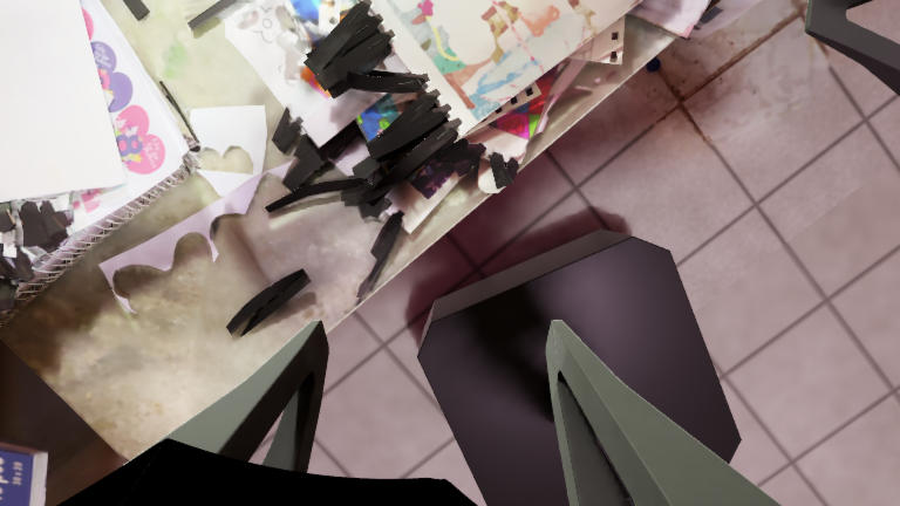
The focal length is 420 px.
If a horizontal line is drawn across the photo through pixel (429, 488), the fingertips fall above it.
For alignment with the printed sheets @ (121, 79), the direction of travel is left.
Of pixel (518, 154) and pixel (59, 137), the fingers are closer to pixel (518, 154).
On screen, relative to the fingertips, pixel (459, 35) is higher.
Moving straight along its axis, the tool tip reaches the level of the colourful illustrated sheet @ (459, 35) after 0.25m.
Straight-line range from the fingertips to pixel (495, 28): 0.26m.
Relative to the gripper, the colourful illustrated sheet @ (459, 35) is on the right.
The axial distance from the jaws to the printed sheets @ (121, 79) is 0.23m.
